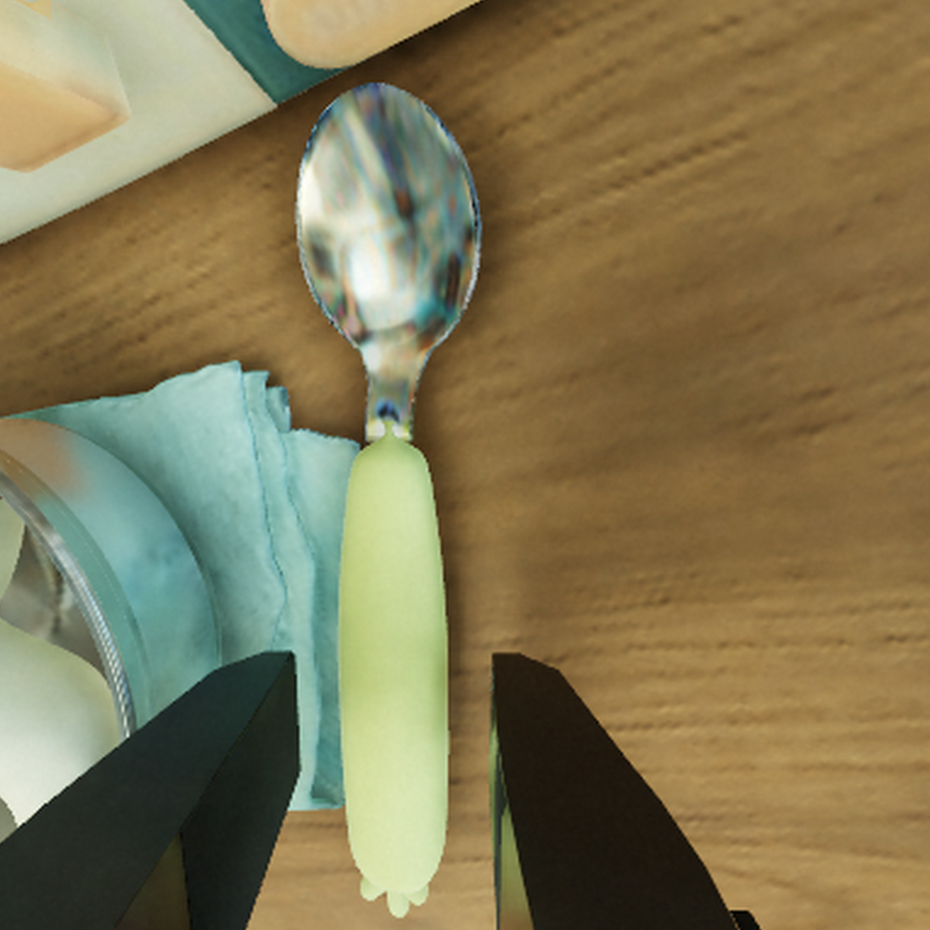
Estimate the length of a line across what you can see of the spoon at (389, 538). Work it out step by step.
Actual span ≈ 14.1 cm
Opposite edges: (389, 85), (389, 903)
Apparent span = 903 − 85 = 818 px
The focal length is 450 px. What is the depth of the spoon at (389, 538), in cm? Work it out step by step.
Distance = focal length × actual span ÷ apparent span = 450 × 14.1 ÷ 818 = 7.8 cm
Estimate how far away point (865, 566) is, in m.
0.078
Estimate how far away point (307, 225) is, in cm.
7.3
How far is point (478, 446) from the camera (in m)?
0.087
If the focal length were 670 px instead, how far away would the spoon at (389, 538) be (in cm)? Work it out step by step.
Distance = focal length × actual span ÷ apparent span = 670 × 14.1 ÷ 818 = 11.5 cm
